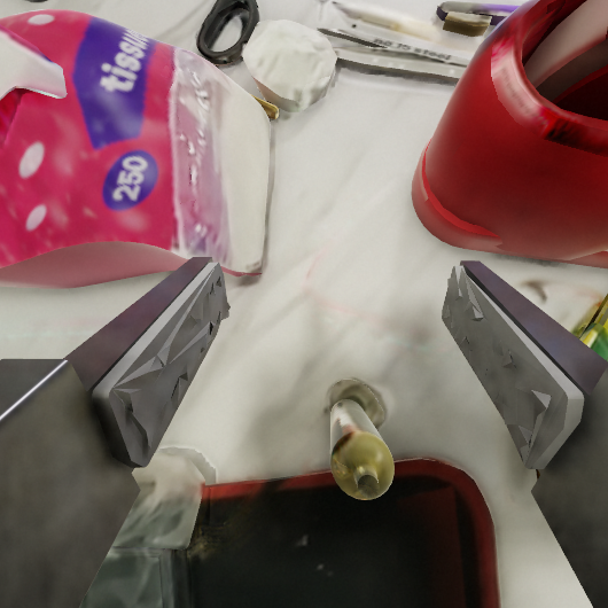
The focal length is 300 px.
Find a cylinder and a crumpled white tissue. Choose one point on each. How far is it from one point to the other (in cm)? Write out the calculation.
Cylinder: at (350, 399), depth ≈ 16.1 cm
Crumpled white tissue: at (294, 71), depth ≈ 16.6 cm
Offset in the image plane ≈ 18.4 cm
Depth offset = 16.6 - 16.1 = 0.5 cm
Total distance = √(offset in the image plane² + depth offset²) = √(18.4² + 0.5²) = 18.4 cm
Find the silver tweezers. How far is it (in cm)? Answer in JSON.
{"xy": [359, 56], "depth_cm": 17.6}
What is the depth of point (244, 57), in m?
0.166
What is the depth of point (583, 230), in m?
0.111
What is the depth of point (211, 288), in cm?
6.2
